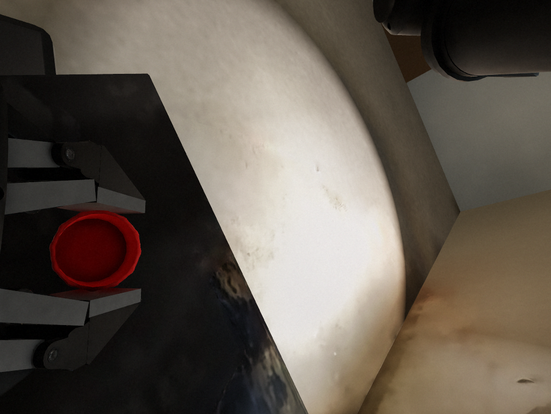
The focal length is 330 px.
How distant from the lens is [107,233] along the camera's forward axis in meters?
0.17

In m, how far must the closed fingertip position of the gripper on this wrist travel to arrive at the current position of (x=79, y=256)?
0.02

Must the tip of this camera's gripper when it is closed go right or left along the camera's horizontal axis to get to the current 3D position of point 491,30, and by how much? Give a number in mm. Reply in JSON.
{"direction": "right", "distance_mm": 220}

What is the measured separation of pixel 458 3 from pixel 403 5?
2.50 inches

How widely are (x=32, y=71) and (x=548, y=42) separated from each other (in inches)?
39.13

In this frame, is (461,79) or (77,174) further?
(461,79)

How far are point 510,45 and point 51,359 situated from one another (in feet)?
0.94

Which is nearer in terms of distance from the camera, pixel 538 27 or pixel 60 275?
pixel 60 275

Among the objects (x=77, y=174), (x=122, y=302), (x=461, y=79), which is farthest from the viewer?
(x=461, y=79)

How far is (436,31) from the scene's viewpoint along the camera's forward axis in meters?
0.27

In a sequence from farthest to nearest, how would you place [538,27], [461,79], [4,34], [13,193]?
[4,34] > [461,79] > [538,27] > [13,193]

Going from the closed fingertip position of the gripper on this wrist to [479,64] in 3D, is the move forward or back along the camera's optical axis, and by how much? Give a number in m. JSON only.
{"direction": "forward", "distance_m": 0.090}

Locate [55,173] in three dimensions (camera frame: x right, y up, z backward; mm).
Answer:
(-81, 12, -121)

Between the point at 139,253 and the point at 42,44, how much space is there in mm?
963

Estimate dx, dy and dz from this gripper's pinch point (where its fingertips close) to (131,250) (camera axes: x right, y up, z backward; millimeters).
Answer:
(4, -1, -7)

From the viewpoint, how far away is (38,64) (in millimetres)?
811

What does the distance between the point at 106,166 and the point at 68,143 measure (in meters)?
0.02

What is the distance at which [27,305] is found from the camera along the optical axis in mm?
91

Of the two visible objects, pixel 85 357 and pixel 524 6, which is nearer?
pixel 85 357

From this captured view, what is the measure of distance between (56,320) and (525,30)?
275mm

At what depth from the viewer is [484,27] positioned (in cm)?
22.2

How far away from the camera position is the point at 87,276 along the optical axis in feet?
0.54

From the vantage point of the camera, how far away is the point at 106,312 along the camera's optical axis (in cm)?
12.7

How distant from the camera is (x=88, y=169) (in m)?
0.12

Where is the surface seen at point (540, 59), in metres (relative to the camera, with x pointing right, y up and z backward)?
(0.162, 0.090, -0.201)

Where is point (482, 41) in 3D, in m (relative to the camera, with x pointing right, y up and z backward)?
(0.145, 0.115, -0.228)

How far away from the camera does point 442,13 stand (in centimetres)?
26.3
